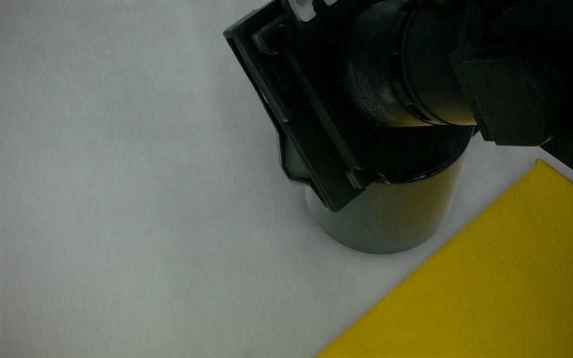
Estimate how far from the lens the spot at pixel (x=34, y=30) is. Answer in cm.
about 77.3 cm
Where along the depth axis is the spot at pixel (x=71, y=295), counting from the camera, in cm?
about 66.9 cm
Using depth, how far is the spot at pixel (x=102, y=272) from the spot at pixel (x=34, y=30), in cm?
about 18.9 cm
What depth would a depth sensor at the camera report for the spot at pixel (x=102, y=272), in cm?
about 67.7 cm
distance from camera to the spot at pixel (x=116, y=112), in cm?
about 73.8 cm
